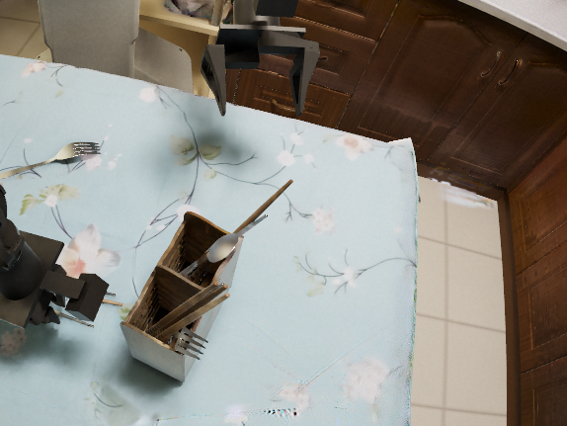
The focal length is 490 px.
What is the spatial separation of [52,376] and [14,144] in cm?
35.9

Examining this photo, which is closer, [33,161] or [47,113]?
[33,161]

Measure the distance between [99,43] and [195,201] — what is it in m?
0.413

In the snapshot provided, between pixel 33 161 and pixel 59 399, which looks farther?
pixel 33 161

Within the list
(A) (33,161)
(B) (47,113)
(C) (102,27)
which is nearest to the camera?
(A) (33,161)

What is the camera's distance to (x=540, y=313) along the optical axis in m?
1.360

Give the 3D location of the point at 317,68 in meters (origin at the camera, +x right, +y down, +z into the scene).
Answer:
(0.100, -0.447, 1.459)

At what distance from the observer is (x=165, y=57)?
1.290m

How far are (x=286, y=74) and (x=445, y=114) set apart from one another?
20.91 inches

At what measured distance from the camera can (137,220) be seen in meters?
0.656

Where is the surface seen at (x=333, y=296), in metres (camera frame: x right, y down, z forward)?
(0.068, 0.114, 0.658)

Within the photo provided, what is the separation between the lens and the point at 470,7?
1.161 metres

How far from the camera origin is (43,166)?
66.6 centimetres

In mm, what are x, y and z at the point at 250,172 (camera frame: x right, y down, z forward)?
(-50, -61, 736)

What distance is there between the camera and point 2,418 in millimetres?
484

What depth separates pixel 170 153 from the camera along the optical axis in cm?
72.0

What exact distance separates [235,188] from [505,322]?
4.225 ft

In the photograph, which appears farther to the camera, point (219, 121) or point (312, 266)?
point (219, 121)

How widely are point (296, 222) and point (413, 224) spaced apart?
0.190 meters

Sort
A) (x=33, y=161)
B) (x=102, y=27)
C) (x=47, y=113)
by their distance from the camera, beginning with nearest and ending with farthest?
(x=33, y=161), (x=47, y=113), (x=102, y=27)

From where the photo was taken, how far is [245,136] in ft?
2.517

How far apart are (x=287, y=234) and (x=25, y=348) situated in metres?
0.392

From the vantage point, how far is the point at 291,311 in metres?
0.636
